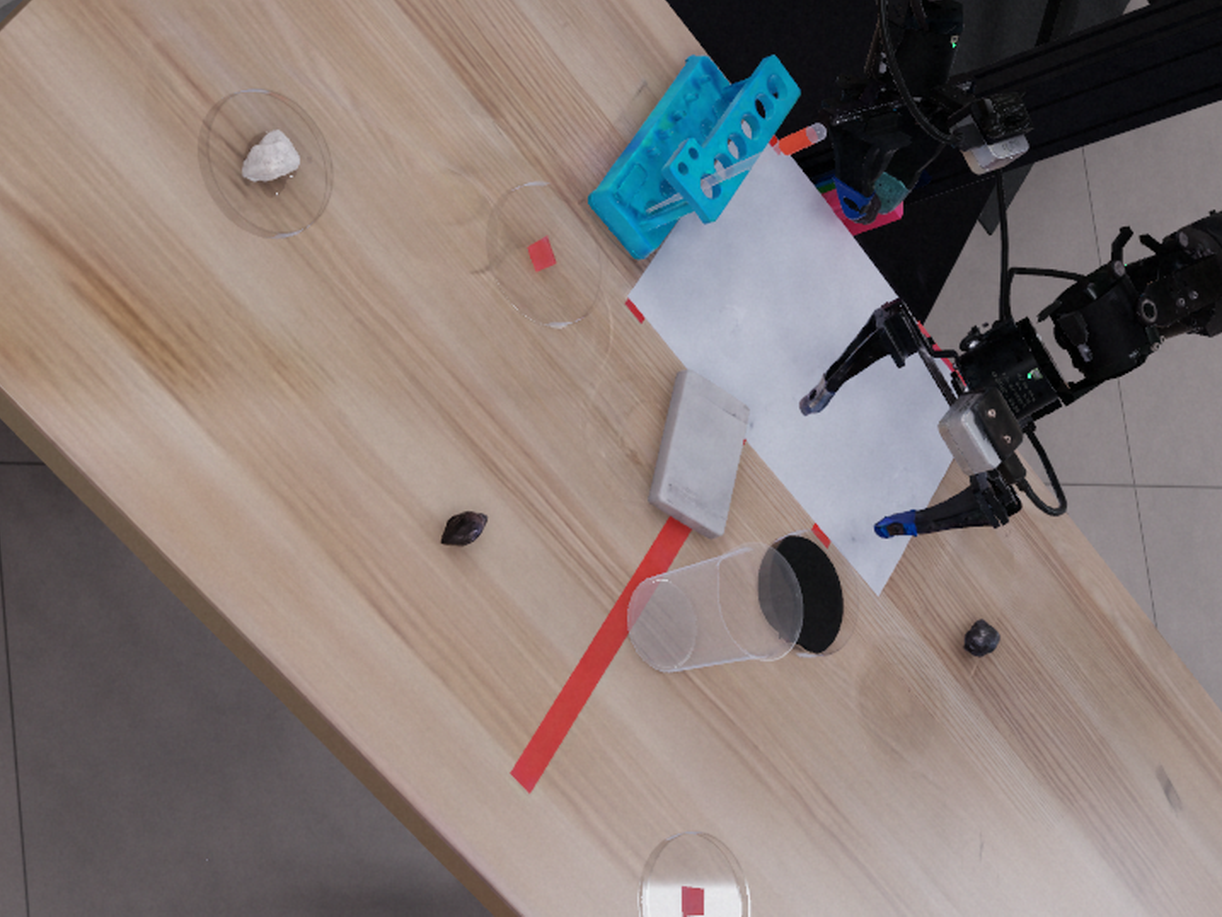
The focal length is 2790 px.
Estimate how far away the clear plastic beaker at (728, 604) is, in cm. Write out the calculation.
Actual size ~ 11.5 cm
Edge pixels: (627, 616), (802, 596)
Size in pixels = sqrt((802 - 627)**2 + (616 - 596)**2) = 176 px
Distance from the camera = focal length * actual size / size in pixels = 2790 * 11.5 / 176 = 182.3 cm
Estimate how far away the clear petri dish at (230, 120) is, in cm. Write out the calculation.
Actual size ~ 9.2 cm
Edge pixels: (231, 93), (300, 231)
Size in pixels = sqrt((300 - 231)**2 + (231 - 93)**2) = 154 px
Distance from the camera = focal length * actual size / size in pixels = 2790 * 9.2 / 154 = 166.7 cm
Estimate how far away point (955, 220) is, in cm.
252.5
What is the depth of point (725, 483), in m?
1.898
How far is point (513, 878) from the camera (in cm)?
170.7
